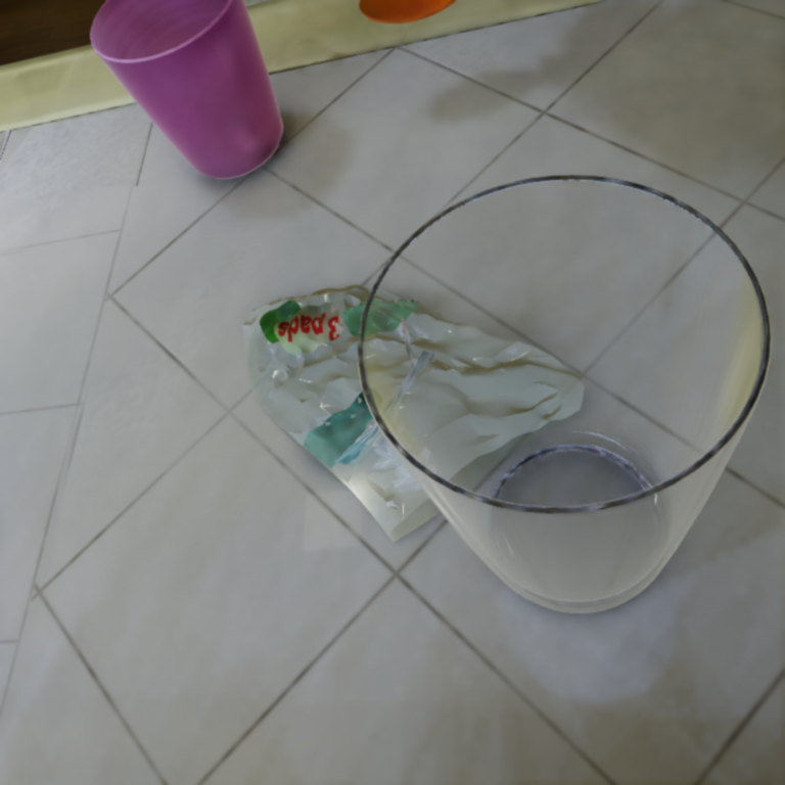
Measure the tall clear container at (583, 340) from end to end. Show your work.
Actual span: about 8.7 cm
Edges: (435, 504), (716, 223)
Apparent span = sqrt((716 - 435)^2 + (504 - 223)^2) = 397 px
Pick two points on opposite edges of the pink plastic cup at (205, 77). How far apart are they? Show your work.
Actual span: about 6.7 cm
Edges: (134, 101), (263, 58)
Apparent span = sqrt((263 - 134)^2 + (101 - 58)^2) = 136 px
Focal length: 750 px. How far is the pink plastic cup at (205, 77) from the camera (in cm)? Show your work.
Depth = focal length * actual span / apparent span = 750 * 6.7 / 136 = 36.9 cm
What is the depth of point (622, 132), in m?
0.356
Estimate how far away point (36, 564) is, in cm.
32.1
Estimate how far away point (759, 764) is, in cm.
22.3
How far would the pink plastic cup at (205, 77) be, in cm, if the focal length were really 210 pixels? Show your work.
Depth = focal length * actual span / apparent span = 210 * 6.7 / 136 = 10.3 cm
